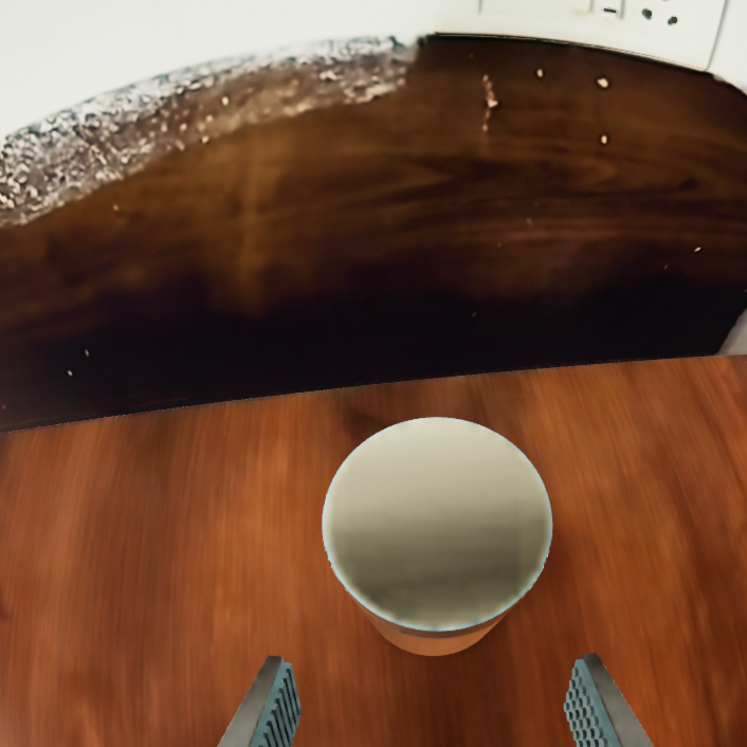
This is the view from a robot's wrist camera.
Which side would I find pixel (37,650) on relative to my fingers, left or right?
left
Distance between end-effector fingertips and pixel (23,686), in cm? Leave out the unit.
28.9
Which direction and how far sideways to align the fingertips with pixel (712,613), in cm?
right 17.1
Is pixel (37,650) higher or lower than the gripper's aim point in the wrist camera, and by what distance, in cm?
down 8.7
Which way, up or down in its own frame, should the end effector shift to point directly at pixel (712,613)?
down
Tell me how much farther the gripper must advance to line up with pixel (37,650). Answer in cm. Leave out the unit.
5.7
